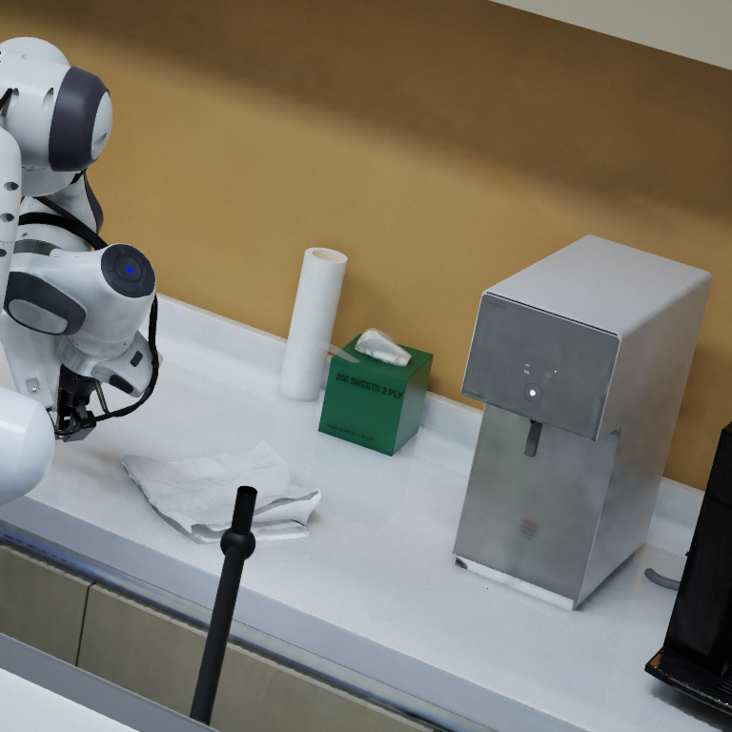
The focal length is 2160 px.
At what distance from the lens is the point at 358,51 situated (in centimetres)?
297.7

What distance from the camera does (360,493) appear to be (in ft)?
9.24

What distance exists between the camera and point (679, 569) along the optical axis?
109.39 inches

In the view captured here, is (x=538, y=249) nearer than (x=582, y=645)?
No

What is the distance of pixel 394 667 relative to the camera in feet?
8.05

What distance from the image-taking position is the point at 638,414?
8.395 ft

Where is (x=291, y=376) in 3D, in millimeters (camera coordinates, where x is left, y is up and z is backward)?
(106, -16, -3057)

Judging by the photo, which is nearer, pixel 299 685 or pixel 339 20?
pixel 299 685

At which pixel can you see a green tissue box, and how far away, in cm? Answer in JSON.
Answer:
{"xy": [383, 416], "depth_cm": 293.2}

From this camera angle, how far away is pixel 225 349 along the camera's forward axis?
3.18 m

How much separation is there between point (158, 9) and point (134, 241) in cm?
35.2

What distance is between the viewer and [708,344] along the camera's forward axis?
112.16 inches

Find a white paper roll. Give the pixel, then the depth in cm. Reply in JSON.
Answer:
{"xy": [328, 265], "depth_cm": 298.7}

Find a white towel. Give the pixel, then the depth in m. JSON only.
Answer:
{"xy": [195, 498], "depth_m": 2.677}

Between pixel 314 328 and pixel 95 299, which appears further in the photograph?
pixel 314 328

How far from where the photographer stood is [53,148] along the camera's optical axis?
208.8 centimetres

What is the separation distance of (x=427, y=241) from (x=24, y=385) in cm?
70.4

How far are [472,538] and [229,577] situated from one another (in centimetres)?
60.6

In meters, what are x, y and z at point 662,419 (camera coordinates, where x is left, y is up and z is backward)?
(-0.368, -0.067, -2.675)

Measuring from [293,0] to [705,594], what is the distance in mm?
1073
